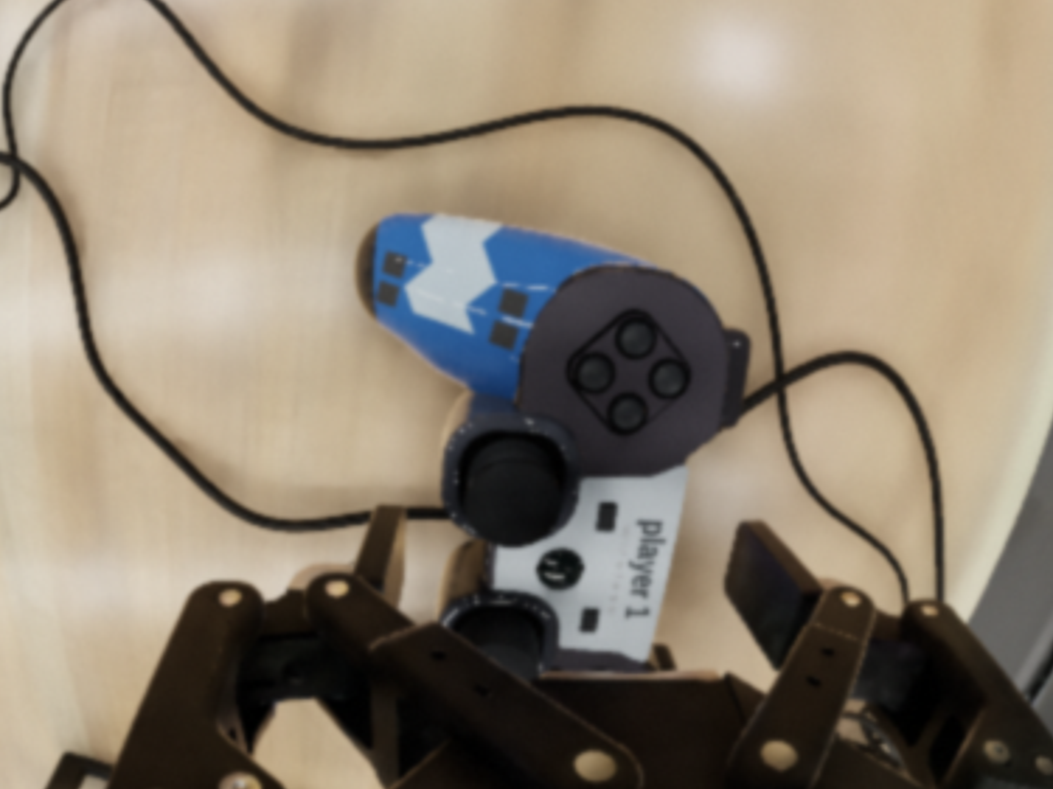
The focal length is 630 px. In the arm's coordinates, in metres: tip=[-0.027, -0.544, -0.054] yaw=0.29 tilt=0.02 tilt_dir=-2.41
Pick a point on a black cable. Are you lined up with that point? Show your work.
Black cable: at (147, 428)
Going straight down, the gripper lands at: (565, 516)
Offset right in the picture ~ -0.125 m
Offset up in the picture ~ 0.014 m
Picture right, in the arm's axes = (cos(yaw), sin(yaw)) = (cos(0.29), sin(0.29)) = (0.958, 0.286)
Picture up, in the arm's axes = (-sin(yaw), cos(yaw)) = (-0.286, 0.958)
Move = offset right * picture right + offset up * picture up = -0.125 * (0.958, 0.286) + 0.014 * (-0.286, 0.958) = (-0.124, -0.022) m
New position = tip + move = (-0.027, -0.544) + (-0.124, -0.022) = (-0.151, -0.566) m
Distance to move = sqrt((-0.124)**2 + (-0.022)**2) = 0.126 m
Lined up (within 0.02 m)? 0.126 >= 0.02, so no
